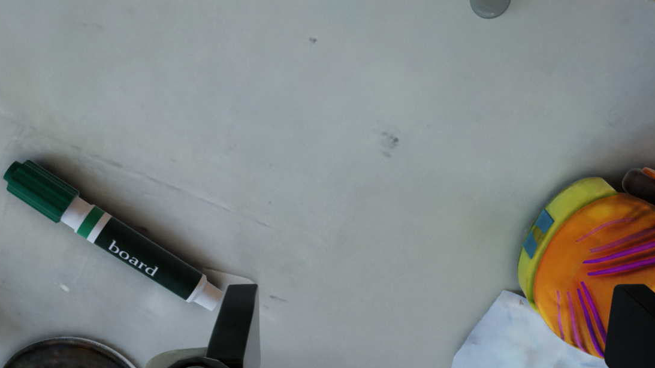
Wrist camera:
The estimate for the length of the green marker at (151, 264) is 3.6 in.
For the green marker at (151, 264), the width is 0.7 in.
